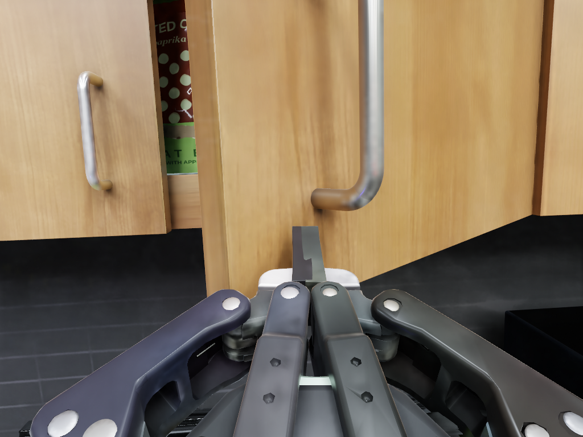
Prompt: How far from the camera would you say the point at (440, 283) is?
Response: 71.0 centimetres

Prompt: How far from the camera would you say the point at (494, 369) is?
Response: 9.1 centimetres

Prompt: How far from the camera would you say the point at (418, 169) is?
Response: 23.4 centimetres

Prompt: How far from the camera would you say the point at (250, 62) is?
Response: 14.3 centimetres

Prompt: How far from the camera would you say the point at (379, 68) is?
Response: 14.1 centimetres

Prompt: How far from the camera would you say the point at (384, 187) is?
Response: 21.0 centimetres

Prompt: Guess how far the point at (427, 221) is from the lens.
Response: 24.8 centimetres

